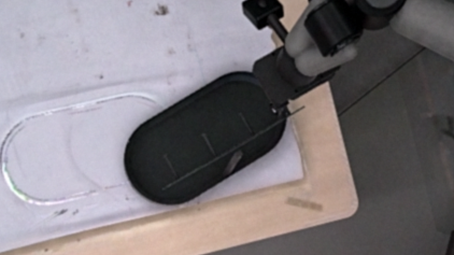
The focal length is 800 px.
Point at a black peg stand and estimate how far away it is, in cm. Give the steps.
Pixel: (214, 145)
Edge pixels: (186, 95), (234, 174)
Apparent span = √((234 - 186)² + (174 - 95)²) = 92 px
Actual span ≈ 15.6 cm
Distance from the camera = focal length · actual span / apparent span = 800 · 15.6 / 92 = 135.7 cm
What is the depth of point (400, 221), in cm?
209.0
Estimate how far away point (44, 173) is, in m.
1.327
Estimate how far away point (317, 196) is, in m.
1.422
